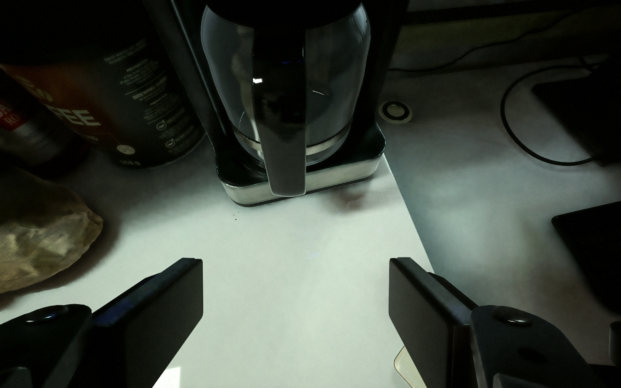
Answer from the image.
The depth of the surface at [384, 270] is 0.278 metres.
From the viewpoint of this photo, the glass coffee pot at [298, 85] is 0.135 metres away.
Seen from the camera, the surface at [168, 182] lies at a depth of 0.329 metres.
Between the surface at [469, 256] and the surface at [610, 182], the nearer to the camera turns out to be the surface at [469, 256].
As the crow flies, the glass coffee pot at [298, 85] to the surface at [469, 256] is 0.427 metres.
